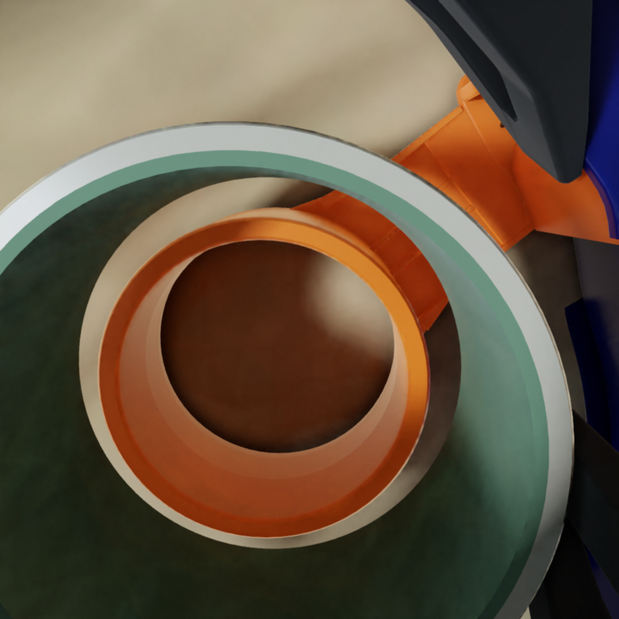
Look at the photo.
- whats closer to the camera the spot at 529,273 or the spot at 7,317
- The spot at 7,317.
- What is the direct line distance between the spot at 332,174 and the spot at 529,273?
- 11.0 cm.
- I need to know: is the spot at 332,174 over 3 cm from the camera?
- Yes.
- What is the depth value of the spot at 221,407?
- 18.3 cm.
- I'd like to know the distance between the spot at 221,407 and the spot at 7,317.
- 9.6 cm.
